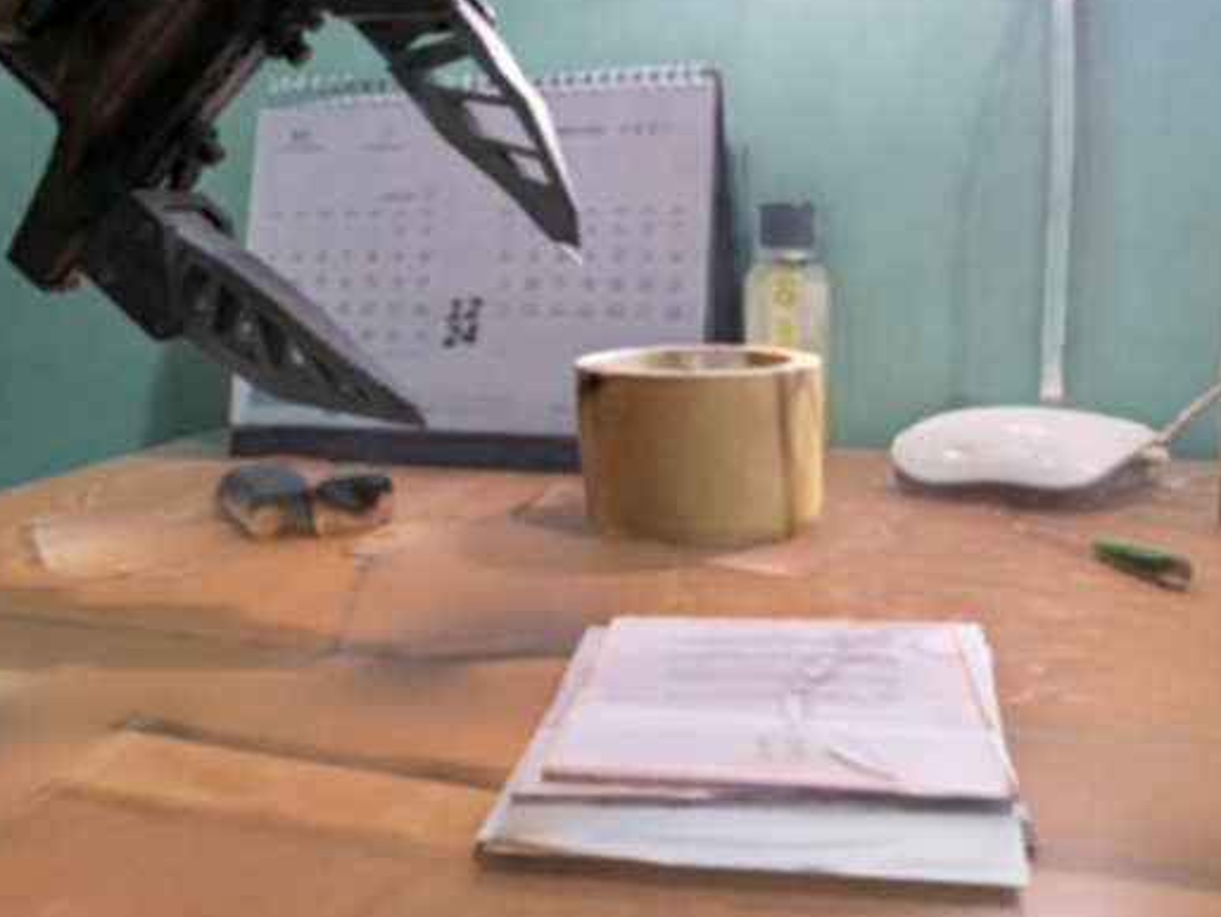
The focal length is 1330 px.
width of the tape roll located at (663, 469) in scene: 9.3 centimetres.
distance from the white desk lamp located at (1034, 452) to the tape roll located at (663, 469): 16.0 centimetres.
